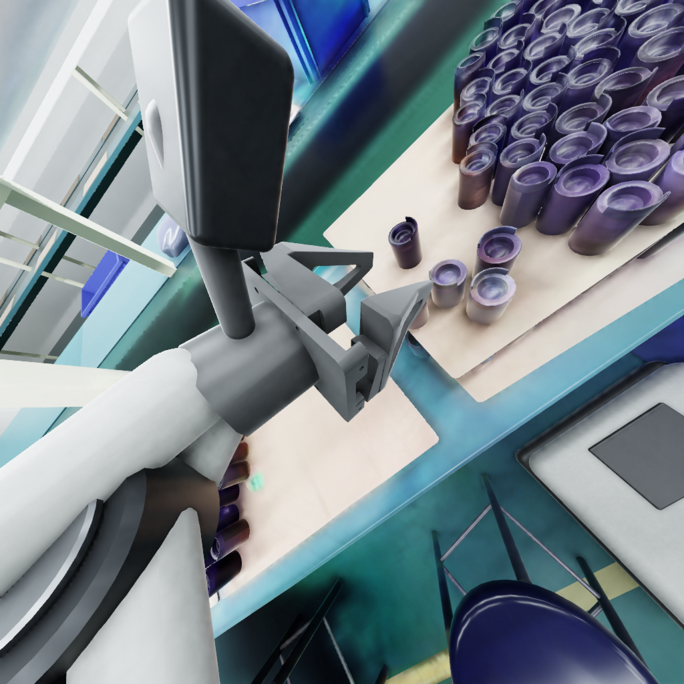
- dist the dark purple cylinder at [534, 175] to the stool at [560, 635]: 0.68 metres
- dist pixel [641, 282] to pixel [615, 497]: 0.66 metres
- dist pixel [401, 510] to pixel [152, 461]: 1.07 metres
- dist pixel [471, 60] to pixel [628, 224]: 0.26 metres
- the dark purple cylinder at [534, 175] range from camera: 0.18 metres
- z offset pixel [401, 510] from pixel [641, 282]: 0.66 metres
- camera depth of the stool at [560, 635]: 0.35 metres
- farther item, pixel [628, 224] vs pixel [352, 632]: Pixel [352, 632]
